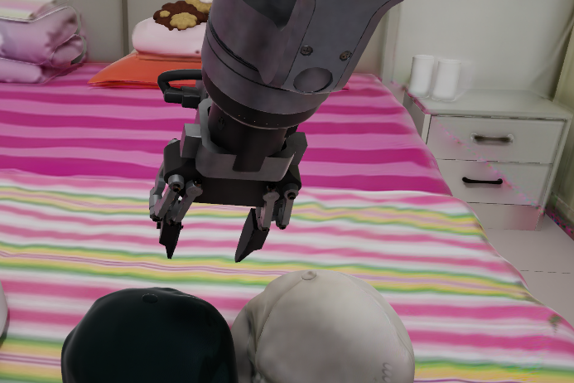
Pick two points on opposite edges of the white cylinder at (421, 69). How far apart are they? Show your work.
True size: about 15.3 cm
Opposite edges: (418, 97), (424, 54)
Size in pixels = sqrt((424 - 418)^2 + (97 - 54)^2) = 43 px
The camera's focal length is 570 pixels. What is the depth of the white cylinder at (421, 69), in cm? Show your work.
Depth = focal length * true size / size in pixels = 570 * 15.3 / 43 = 202.8 cm
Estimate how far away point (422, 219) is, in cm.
95.9
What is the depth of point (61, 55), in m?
1.936
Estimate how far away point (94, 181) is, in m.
1.106
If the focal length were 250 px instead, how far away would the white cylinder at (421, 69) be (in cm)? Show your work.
Depth = focal length * true size / size in pixels = 250 * 15.3 / 43 = 89.0 cm
